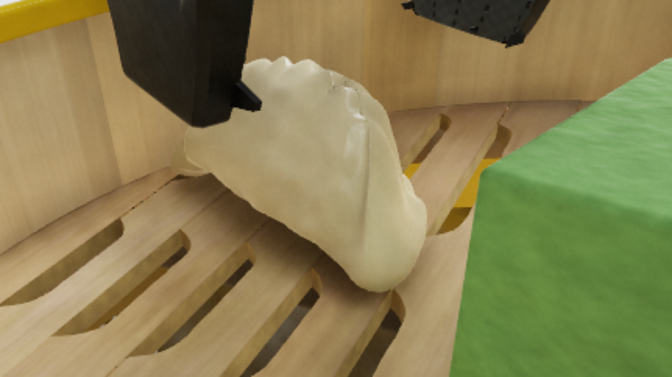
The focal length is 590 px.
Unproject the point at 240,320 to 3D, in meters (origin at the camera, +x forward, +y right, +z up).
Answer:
(0.085, -0.014, -0.020)

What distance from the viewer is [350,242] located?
89 mm

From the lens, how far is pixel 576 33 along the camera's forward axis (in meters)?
0.154

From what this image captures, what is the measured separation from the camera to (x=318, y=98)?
0.311ft

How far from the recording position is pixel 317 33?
0.473 ft

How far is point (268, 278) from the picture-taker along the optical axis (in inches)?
3.73

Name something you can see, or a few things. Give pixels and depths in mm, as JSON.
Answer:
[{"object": "beige dumpling", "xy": [359, 217], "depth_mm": 89}]

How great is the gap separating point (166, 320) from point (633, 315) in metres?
0.060

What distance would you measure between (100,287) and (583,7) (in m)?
0.120

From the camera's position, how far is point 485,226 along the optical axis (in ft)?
0.173

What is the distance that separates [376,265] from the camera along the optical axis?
0.088m

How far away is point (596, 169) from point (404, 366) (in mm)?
37

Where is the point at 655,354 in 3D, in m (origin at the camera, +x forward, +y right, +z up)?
(0.047, 0.022, -0.012)

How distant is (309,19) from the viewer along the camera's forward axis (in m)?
0.142
